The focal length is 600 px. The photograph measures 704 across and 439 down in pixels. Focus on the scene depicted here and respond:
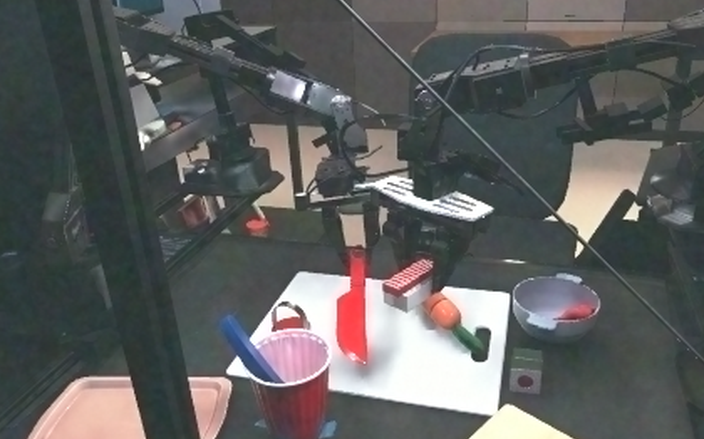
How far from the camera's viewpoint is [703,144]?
104.9cm

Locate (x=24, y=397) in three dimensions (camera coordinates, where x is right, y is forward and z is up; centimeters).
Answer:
(-41.4, 77.9, -22.6)

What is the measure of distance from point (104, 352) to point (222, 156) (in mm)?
544

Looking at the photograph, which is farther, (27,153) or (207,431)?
(27,153)

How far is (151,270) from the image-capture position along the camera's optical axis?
0.961 ft

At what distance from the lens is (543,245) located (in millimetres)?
1448

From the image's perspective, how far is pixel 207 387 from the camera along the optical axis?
794mm

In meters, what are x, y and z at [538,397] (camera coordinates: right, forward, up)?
(0.234, 0.745, -0.223)

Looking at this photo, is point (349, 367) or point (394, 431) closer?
point (394, 431)

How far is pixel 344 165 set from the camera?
0.774 meters

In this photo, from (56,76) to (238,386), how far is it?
62.0 cm

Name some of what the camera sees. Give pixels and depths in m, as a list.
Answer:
- red plastic cup (289, 409): 0.654 m
- blue utensil handle (238, 344): 0.652 m
- grey bowl (533, 309): 0.904 m

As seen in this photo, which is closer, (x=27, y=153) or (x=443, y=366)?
(x=443, y=366)

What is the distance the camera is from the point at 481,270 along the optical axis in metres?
1.031

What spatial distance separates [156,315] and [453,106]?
412mm

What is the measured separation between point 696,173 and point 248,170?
2.889ft

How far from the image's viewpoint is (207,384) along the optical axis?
0.794 meters

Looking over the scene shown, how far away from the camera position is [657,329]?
856 mm
